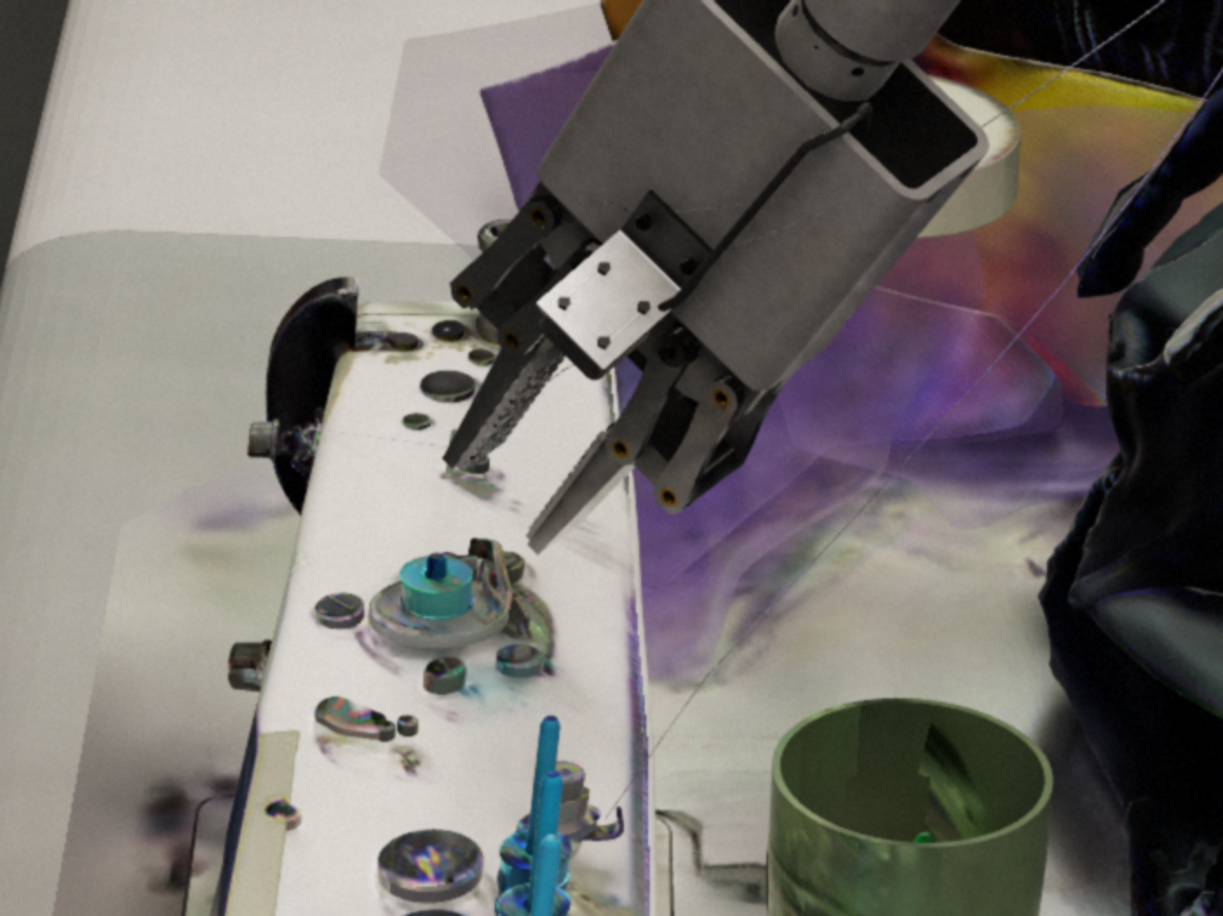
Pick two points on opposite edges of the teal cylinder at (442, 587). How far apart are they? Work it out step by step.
True size ≈ 2.2 cm
Edge pixels: (402, 587), (471, 587)
Size in pixels = 471 − 402 = 69 px
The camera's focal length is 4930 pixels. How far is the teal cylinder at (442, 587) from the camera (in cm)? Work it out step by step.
Depth = focal length × true size / size in pixels = 4930 × 2.2 / 69 = 157.2 cm
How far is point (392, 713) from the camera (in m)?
1.497
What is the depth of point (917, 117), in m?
1.351
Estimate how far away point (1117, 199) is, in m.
1.878
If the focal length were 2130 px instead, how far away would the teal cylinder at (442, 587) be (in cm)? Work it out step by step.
Depth = focal length × true size / size in pixels = 2130 × 2.2 / 69 = 67.9 cm
